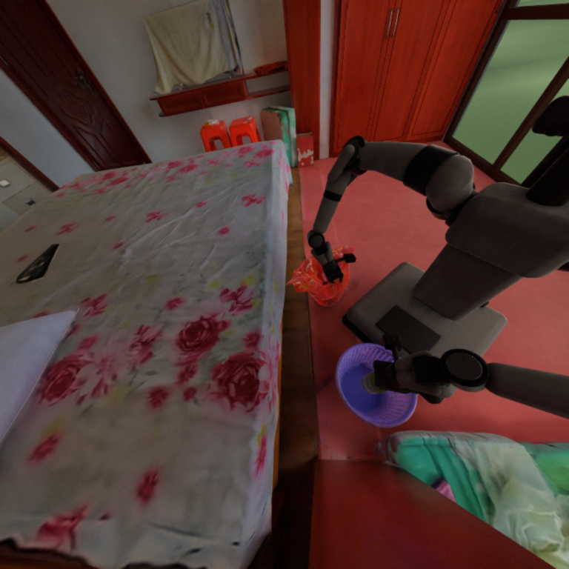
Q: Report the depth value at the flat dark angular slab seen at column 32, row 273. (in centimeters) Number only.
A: 88.6
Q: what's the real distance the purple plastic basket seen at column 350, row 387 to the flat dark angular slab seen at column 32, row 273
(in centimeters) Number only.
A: 161.5
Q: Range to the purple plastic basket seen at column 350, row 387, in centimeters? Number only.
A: 86.9
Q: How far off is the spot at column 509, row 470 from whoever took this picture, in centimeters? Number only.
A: 60.4
